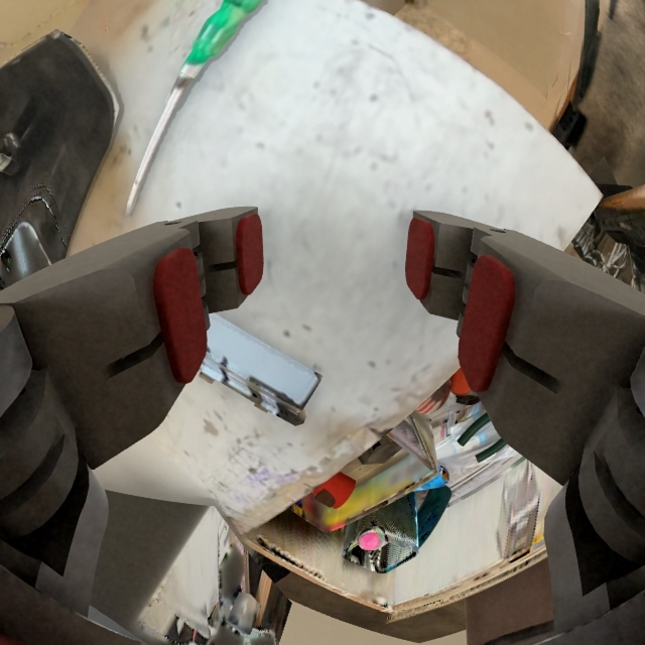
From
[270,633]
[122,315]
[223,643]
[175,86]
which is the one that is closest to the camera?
[122,315]

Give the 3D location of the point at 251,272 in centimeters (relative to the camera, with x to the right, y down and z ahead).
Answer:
(-2.8, -2.0, 12.2)

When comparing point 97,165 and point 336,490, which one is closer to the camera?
point 97,165

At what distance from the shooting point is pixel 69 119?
15.7cm

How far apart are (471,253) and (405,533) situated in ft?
1.148

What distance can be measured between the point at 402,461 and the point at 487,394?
312 millimetres

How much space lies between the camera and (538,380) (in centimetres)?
5.0

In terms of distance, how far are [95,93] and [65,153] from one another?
2.36 inches

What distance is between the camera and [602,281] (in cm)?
4.3

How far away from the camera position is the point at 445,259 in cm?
10.3

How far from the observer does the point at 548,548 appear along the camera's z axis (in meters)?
0.033

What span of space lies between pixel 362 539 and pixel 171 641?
0.224 m

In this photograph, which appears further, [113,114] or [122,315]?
[113,114]

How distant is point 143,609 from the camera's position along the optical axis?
0.416 ft

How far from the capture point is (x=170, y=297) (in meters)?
0.060

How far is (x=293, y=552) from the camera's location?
29.4cm

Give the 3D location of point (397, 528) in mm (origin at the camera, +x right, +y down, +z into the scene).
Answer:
(89, 244, 312)
